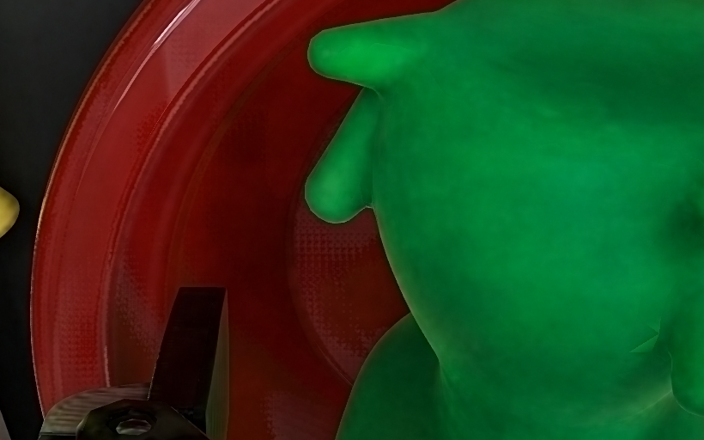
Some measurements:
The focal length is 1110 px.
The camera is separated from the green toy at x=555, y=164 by 13.5 cm.
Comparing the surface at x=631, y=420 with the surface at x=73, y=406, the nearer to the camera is the surface at x=73, y=406.
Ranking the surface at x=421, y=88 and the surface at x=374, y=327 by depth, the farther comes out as the surface at x=374, y=327.
